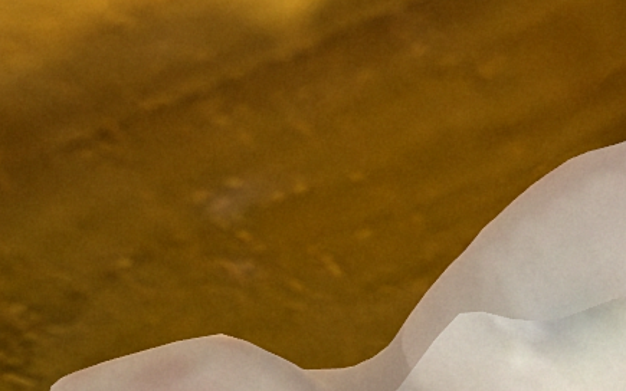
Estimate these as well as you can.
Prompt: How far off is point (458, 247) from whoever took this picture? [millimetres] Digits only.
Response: 168

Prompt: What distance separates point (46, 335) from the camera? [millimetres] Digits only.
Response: 163

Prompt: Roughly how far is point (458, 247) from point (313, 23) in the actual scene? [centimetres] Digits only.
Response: 4.2

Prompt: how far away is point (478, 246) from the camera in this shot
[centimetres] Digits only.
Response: 9.4

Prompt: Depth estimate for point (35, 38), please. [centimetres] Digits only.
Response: 13.7

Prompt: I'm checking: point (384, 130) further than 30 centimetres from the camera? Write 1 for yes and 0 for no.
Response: 0

